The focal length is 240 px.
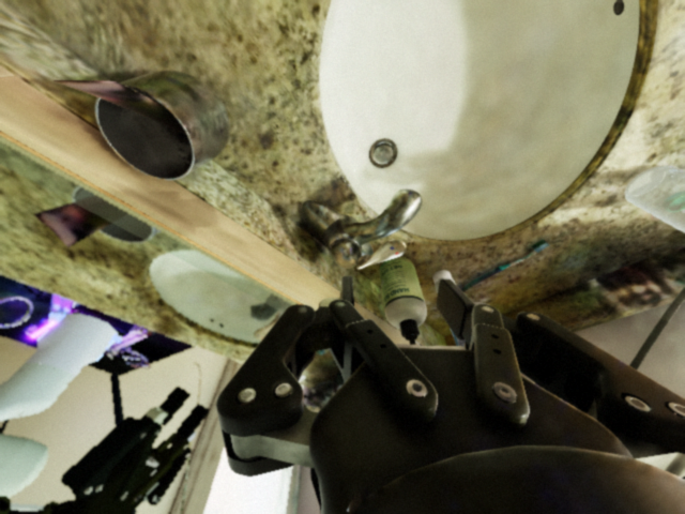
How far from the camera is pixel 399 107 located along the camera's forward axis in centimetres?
42.1

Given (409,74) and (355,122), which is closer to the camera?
(409,74)

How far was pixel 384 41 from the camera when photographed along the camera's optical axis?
352mm

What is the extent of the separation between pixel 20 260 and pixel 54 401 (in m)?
0.097

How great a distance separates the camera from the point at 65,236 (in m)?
0.185

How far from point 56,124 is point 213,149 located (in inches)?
4.91

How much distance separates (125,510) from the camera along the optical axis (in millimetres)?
139

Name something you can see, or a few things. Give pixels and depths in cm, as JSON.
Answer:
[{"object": "faucet", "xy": [395, 216], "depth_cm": 30.1}, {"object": "black cord", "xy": [664, 322], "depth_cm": 33.3}, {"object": "thin pinkish-brown toiletry", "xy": [122, 100], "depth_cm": 18.9}, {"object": "toothbrush", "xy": [539, 247], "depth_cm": 41.8}, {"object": "soap pump bottle", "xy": [397, 271], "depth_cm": 41.5}]

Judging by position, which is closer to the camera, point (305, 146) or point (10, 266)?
point (10, 266)

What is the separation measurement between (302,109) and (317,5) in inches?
3.61

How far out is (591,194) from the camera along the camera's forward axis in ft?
1.180

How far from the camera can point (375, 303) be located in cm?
46.1

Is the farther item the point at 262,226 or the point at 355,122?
the point at 355,122

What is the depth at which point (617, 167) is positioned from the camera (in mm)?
332

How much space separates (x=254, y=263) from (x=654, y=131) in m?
0.533

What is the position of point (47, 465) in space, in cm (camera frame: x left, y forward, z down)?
(16.0, 12.9, 11.3)

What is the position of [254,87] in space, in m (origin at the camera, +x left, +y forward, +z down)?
(0.104, 0.279, -0.199)

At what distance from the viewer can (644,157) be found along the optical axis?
32.3 centimetres
